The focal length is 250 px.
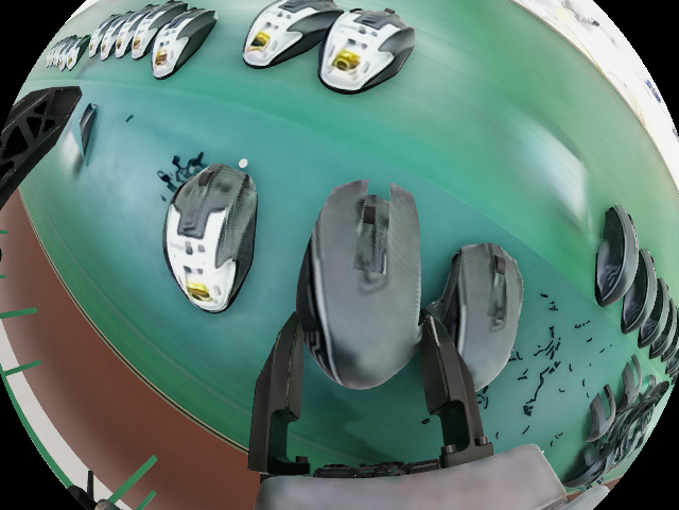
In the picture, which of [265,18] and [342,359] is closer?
[342,359]

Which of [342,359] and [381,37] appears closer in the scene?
[342,359]

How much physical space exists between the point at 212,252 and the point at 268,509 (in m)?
0.159

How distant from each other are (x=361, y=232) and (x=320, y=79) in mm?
145

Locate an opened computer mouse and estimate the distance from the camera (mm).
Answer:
(219,242), 153 mm

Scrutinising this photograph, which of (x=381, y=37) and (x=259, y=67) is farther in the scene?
(x=259, y=67)

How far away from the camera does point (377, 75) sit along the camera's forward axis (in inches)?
6.45

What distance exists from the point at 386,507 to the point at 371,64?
22.9 centimetres

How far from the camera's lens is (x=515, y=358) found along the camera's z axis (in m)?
0.170

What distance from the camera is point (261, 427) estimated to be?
0.075 m

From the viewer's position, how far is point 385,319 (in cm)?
10.3

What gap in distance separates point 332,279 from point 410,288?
34 mm

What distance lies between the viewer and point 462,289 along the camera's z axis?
140 mm

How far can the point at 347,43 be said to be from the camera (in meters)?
0.148

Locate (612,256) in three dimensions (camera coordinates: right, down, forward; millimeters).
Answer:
(281, 2, 142)

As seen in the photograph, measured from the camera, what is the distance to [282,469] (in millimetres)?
65

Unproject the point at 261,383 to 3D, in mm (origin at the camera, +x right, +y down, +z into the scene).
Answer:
(-32, 52, 89)

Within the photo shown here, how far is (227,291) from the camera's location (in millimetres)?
170

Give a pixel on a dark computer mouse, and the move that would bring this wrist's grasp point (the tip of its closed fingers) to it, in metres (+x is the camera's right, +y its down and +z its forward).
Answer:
[614,274], offset (0.274, -0.010, 0.016)

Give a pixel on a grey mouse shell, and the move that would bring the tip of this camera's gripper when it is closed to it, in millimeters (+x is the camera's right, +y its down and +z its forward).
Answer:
(359,335), offset (-3, 5, -21)
